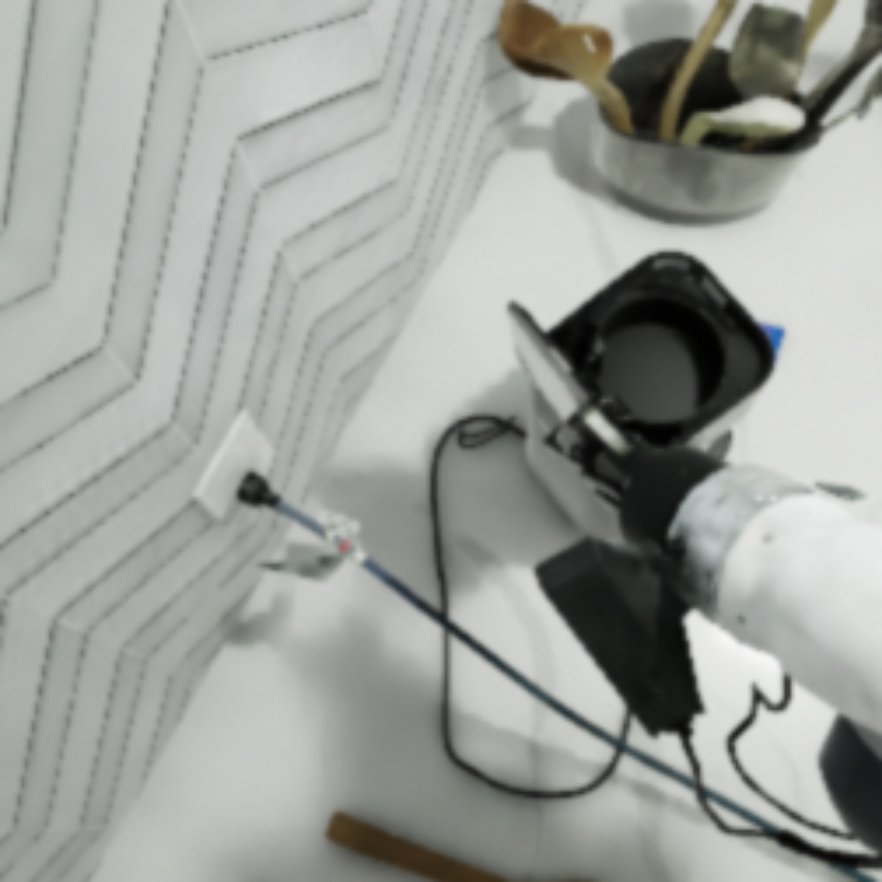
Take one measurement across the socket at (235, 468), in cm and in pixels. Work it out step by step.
Physical size ≈ 7.5 cm
Endpoints: (210, 512), (258, 430)
Size in the image = √((258 - 210)² + (512 - 430)²) = 95 px
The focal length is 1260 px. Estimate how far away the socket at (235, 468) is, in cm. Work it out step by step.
Depth = focal length × physical size / size in the image = 1260 × 7.5 / 95 = 99.5 cm
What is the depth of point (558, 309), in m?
1.29
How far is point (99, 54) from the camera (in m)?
0.59
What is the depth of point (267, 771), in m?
1.17
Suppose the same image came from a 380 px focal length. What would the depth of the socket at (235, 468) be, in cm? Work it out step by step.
Depth = focal length × physical size / size in the image = 380 × 7.5 / 95 = 30.0 cm
